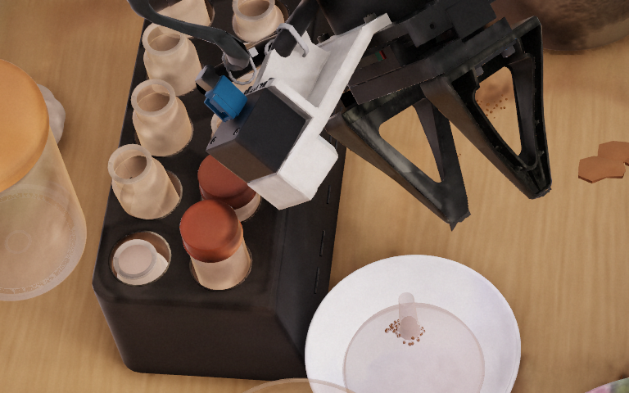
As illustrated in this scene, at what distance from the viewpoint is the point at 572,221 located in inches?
45.16

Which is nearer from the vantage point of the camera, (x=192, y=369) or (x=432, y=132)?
(x=432, y=132)

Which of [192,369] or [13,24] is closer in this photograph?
[192,369]

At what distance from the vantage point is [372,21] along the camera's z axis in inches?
35.24

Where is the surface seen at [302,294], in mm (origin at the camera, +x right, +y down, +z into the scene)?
(-6, 53, 1091)

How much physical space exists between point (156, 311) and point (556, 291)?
0.745 feet

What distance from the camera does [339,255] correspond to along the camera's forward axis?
1.150m

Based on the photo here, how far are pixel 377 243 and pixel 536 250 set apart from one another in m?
0.090

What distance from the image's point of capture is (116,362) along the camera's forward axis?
1.130 meters

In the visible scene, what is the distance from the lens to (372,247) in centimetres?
115.1

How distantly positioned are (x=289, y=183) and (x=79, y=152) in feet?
1.163

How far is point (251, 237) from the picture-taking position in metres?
1.063

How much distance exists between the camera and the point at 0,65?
1.082 meters

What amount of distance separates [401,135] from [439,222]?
0.207 ft

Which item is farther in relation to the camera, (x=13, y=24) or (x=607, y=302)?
(x=13, y=24)

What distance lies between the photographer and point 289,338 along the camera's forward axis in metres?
1.068

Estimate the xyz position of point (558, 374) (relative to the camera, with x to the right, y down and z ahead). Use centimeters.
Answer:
(13.2, 9.6, 110.0)
